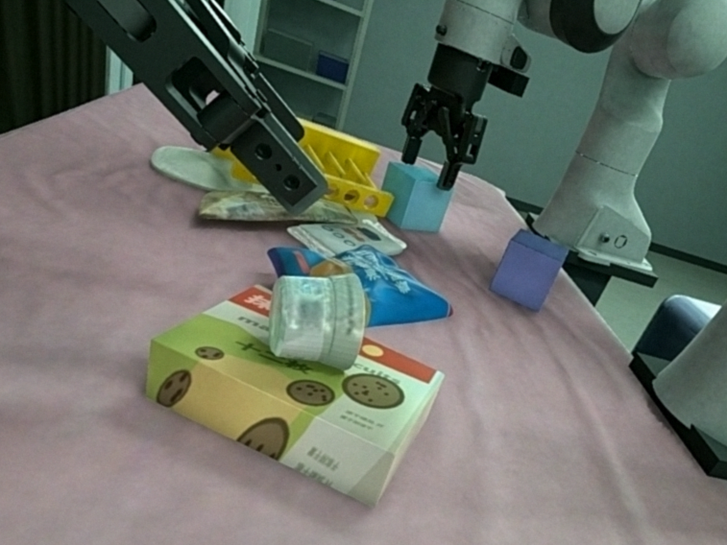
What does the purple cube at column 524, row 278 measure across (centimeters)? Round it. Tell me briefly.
7 cm

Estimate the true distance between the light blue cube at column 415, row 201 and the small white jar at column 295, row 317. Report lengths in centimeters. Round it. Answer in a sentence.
The distance is about 47 cm.

